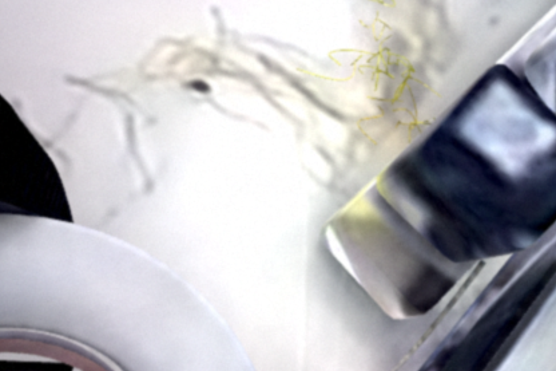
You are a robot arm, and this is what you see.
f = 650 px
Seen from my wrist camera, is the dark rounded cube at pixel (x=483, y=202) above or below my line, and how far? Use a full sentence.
The tool-frame vertical offset from the gripper line to the dark rounded cube at pixel (x=483, y=202) comes out to 3.3 centimeters up.

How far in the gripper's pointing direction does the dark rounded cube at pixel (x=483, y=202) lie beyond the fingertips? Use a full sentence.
The approach-axis offset between the TCP and the dark rounded cube at pixel (x=483, y=202) is 7.9 centimeters.

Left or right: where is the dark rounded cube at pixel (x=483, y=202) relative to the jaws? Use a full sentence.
In the photo, the dark rounded cube at pixel (x=483, y=202) is found to the right of the gripper.

